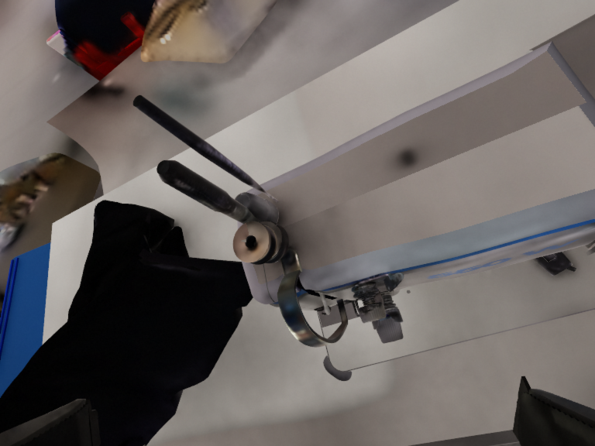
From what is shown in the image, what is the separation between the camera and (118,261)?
1.686 ft

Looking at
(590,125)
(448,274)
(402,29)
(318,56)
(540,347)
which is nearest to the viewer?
(590,125)

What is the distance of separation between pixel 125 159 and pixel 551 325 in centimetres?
98.6

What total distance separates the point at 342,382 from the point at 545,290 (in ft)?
0.754

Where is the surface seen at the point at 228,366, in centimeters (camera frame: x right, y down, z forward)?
(-9.2, 19.2, 44.2)

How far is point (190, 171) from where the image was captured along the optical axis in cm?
13.9

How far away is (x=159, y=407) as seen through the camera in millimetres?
328

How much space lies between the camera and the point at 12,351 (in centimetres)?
72.9

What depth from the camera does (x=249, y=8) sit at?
72.1 centimetres

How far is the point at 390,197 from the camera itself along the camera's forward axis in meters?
0.185

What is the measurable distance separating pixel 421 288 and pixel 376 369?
102 millimetres

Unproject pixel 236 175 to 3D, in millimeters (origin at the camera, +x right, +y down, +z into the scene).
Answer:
(-31, -24, 170)

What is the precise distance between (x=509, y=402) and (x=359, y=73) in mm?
444

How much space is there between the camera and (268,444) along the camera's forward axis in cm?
39.1

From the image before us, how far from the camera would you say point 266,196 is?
0.725 ft

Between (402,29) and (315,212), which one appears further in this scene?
(402,29)

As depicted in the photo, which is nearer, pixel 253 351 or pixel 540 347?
pixel 540 347
